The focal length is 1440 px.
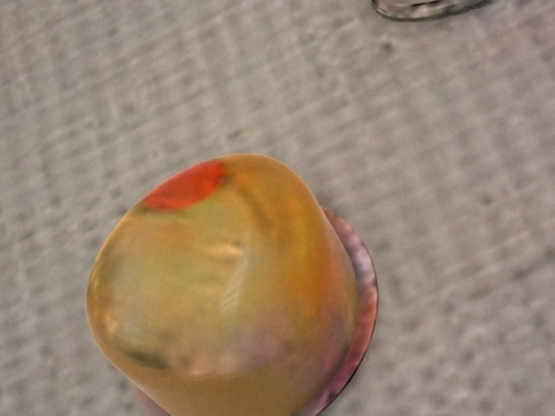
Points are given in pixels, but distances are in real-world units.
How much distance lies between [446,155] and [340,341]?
69mm

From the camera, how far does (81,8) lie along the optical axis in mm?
536

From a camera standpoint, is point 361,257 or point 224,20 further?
point 224,20

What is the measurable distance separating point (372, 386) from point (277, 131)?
0.331 ft

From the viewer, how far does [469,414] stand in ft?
1.281

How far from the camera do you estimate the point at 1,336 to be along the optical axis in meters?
0.472

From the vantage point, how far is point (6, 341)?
0.470m

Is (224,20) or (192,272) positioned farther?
(224,20)

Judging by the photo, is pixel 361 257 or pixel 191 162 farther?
pixel 191 162

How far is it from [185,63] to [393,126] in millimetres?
88

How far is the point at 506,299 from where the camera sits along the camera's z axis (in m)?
0.403

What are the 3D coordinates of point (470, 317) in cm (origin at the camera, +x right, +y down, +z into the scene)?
(5.4, 3.1, 40.5)

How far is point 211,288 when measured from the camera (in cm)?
38.6

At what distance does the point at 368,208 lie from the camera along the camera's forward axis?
1.438 feet

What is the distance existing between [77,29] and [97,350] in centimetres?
13.7

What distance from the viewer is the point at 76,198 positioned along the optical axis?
1.605 ft

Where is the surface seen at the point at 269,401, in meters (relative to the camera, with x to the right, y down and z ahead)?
(-0.002, 0.054, 0.403)
